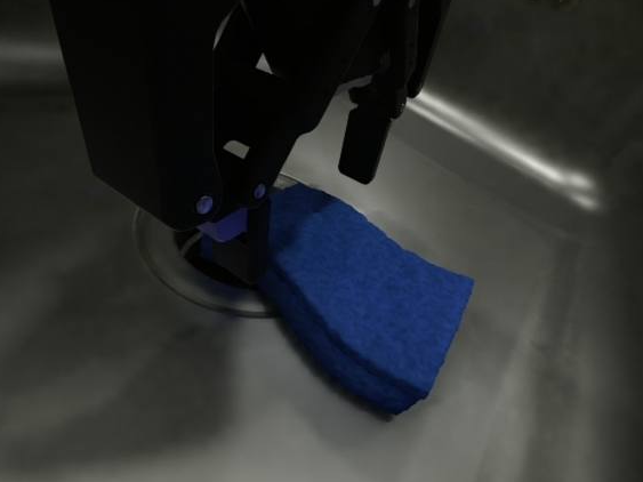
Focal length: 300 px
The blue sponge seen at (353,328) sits 4.3 inches from the camera.
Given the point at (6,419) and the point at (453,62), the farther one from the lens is the point at (453,62).
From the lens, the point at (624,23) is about 11.3 inches away.
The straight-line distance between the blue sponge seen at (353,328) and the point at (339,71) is 3.2 inches.
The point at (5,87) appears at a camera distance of 6.7 inches.
